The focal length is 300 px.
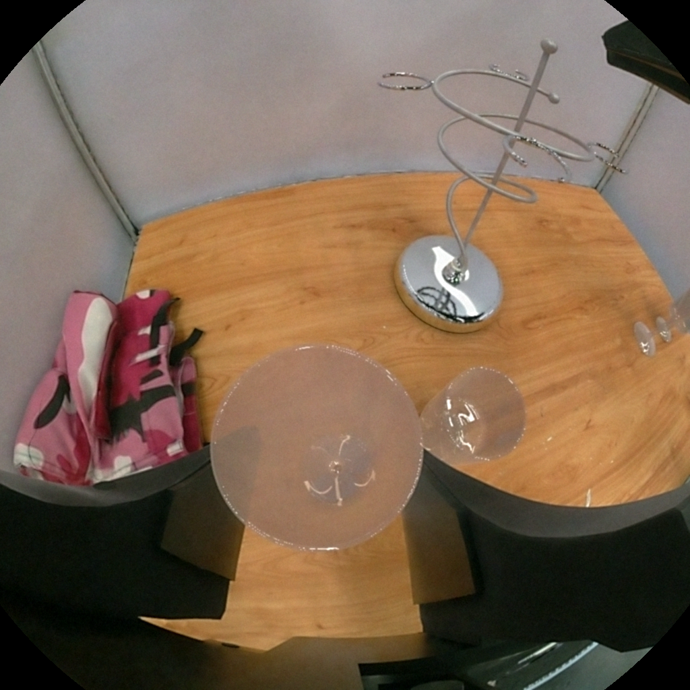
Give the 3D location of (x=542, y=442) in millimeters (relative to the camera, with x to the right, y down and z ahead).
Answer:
(230, 113, 281)

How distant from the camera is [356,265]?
38.0 centimetres

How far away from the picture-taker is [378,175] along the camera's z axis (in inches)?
18.71

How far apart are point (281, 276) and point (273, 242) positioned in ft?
0.215

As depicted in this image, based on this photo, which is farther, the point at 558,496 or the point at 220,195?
the point at 220,195

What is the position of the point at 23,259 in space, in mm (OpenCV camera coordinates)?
(-374, -99, 189)

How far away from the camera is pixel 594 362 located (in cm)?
32.4

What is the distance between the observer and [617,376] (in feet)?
1.031

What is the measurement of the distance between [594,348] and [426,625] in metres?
0.448

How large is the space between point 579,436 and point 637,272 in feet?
1.517

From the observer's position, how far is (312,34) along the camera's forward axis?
0.807ft

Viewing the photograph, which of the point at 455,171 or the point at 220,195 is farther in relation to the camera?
the point at 455,171

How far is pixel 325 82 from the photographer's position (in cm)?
32.4

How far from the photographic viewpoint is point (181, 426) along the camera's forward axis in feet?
0.810

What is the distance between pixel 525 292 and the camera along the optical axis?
370 millimetres

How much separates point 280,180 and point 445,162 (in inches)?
13.00

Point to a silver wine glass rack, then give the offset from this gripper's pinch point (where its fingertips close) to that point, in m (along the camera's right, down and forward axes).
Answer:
(452, 288), offset (0.138, -0.102, 0.225)

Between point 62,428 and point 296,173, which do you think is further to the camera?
point 296,173
